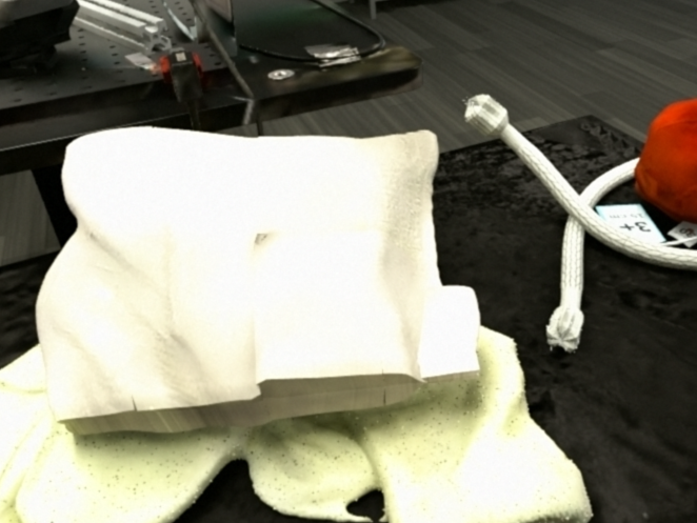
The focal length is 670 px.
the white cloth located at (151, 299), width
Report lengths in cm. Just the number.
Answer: 17.8
